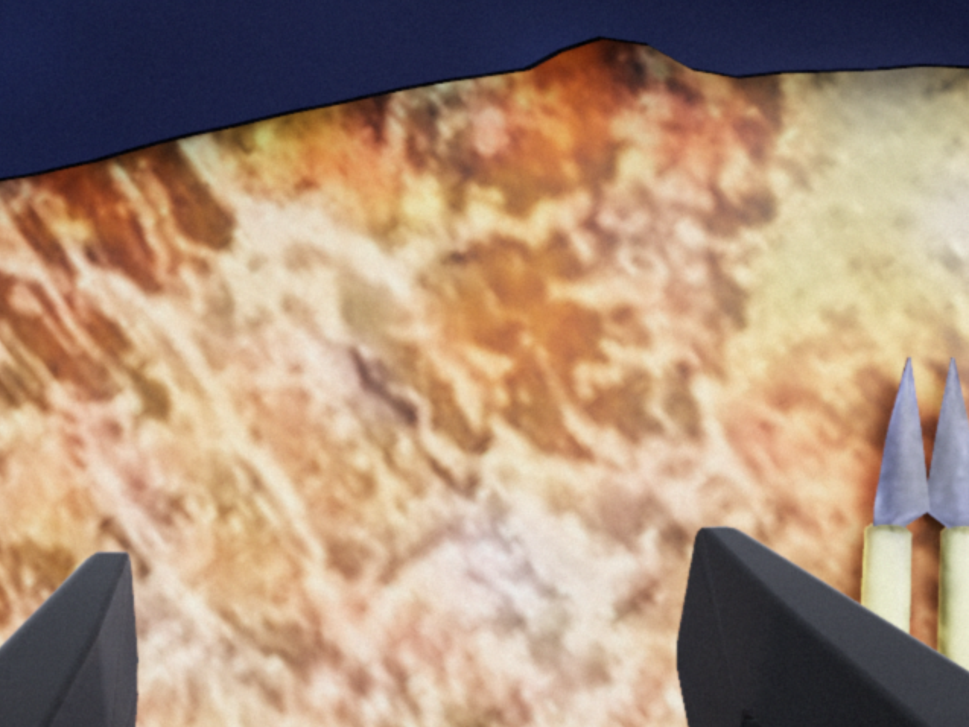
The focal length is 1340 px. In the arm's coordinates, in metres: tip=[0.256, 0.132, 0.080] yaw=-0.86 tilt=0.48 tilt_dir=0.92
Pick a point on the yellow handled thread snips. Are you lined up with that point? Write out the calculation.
Yellow handled thread snips: pixel (965, 537)
Spot straight below the gripper: (428, 407)
Error right in the picture ≈ 0.092 m
Error up in the picture ≈ -0.021 m
Picture right, in the arm's axes = (cos(yaw), sin(yaw)) = (cos(-0.86), sin(-0.86)) = (0.652, -0.758)
Picture up, in the arm's axes = (-sin(yaw), cos(yaw)) = (0.758, 0.652)
Move = error right * picture right + error up * picture up = 0.092 * (0.652, -0.758) + (-0.021) * (0.758, 0.652) = (0.044, -0.083) m
Goal = tip + move = (0.256, 0.132) + (0.044, -0.083) = (0.300, 0.049) m
Distance to move = sqrt(0.044^2 + (-0.083)^2) = 0.094 m
Lined up (within 0.02 m)? 0.094 >= 0.02, so no
